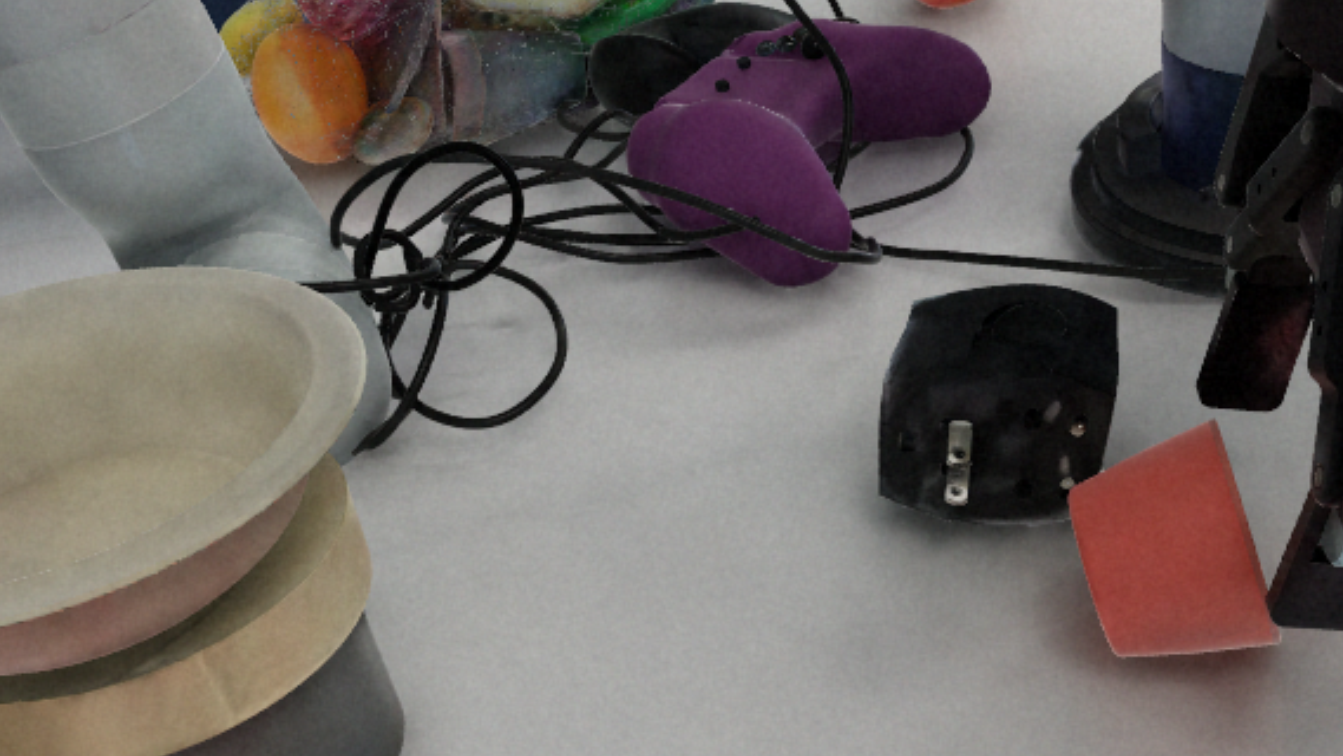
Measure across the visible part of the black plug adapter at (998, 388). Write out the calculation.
Actual size ≈ 6.9 cm
Edge pixels: (993, 524), (1003, 286)
Size in the image = √((1003 - 993)² + (524 - 286)²) = 238 px
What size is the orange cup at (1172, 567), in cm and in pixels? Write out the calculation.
Actual size ≈ 5.1 cm
Edge pixels: (1138, 453), (1197, 651)
Size in the image = √((1197 - 1138)² + (651 - 453)²) = 207 px
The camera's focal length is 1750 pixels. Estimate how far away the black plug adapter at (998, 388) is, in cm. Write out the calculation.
Distance = focal length · actual size / size in the image = 1750 · 6.9 / 238 = 50.7 cm
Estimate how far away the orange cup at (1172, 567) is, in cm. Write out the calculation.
Distance = focal length · actual size / size in the image = 1750 · 5.1 / 207 = 43.1 cm
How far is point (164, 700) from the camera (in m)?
0.40
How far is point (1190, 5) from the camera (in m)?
0.57
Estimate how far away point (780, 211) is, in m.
0.63
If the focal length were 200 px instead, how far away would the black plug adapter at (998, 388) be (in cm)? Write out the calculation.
Distance = focal length · actual size / size in the image = 200 · 6.9 / 238 = 5.8 cm
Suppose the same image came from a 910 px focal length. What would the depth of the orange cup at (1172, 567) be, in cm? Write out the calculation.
Distance = focal length · actual size / size in the image = 910 · 5.1 / 207 = 22.4 cm
